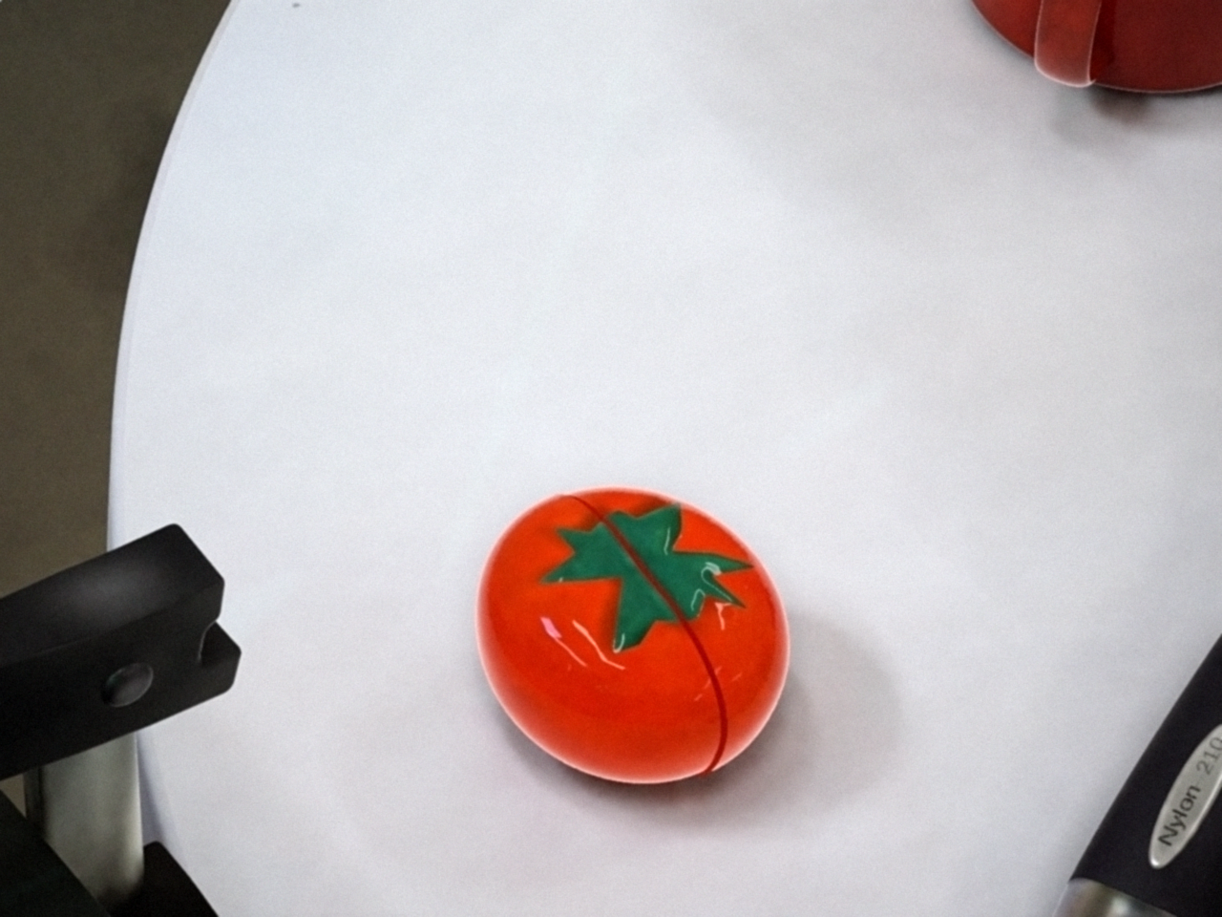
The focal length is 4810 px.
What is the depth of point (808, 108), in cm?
107.6
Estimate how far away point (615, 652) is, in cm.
89.6
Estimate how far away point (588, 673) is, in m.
0.90
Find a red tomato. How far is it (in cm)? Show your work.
Pixel: (647, 665)
Edge pixels: (476, 634), (788, 634)
Span in pixels = 788 − 476 = 312 px
Real span ≈ 5.9 cm
Depth = focal length × real span ÷ span in pixels = 4810 × 5.9 ÷ 312 = 91.0 cm
